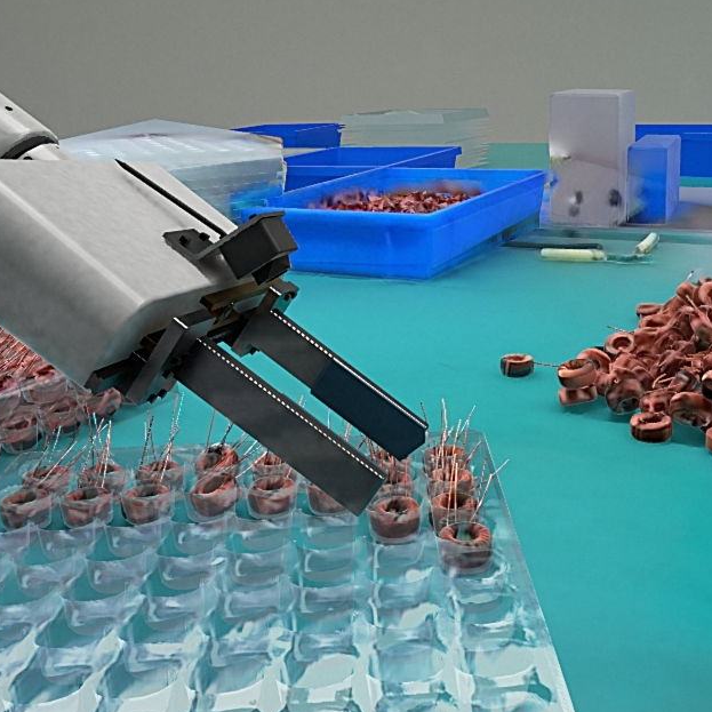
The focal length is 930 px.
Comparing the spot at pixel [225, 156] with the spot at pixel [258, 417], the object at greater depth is the spot at pixel [225, 156].
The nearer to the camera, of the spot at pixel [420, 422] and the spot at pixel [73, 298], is the spot at pixel [73, 298].
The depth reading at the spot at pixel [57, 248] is 13.3 inches.
